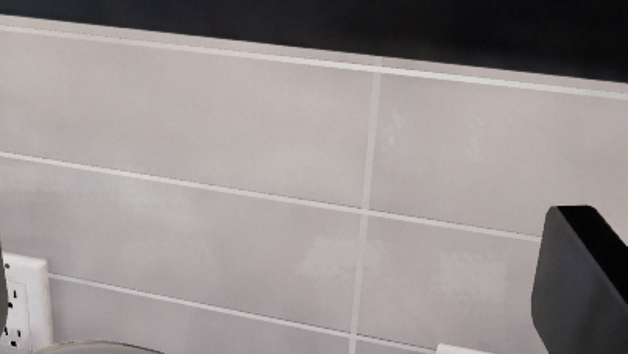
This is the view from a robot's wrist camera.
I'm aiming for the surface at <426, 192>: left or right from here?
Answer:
right
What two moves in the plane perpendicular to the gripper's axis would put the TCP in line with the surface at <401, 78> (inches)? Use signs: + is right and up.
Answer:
4.1, -4.6
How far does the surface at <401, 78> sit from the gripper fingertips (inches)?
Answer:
16.8
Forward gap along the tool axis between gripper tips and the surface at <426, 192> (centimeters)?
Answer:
38.4
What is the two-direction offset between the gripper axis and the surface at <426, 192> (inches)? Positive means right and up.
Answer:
5.0, -7.7
